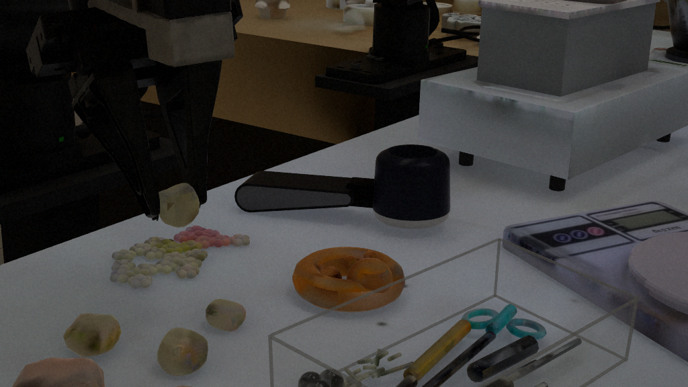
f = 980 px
the depth at the clear tool organizer at [527, 279]? Roughly is fine. Spell it out.
fifty-four centimetres

the depth at the spot at [28, 78]? Roughly is fine. Spell it out.
sixty-seven centimetres

the depth at the short black rod at [492, 369]? Roughly is fine. Spell it out.
forty-six centimetres

the depth at the white electric box at [564, 89]? Roughly is fine. Spell it out.
seventy-four centimetres

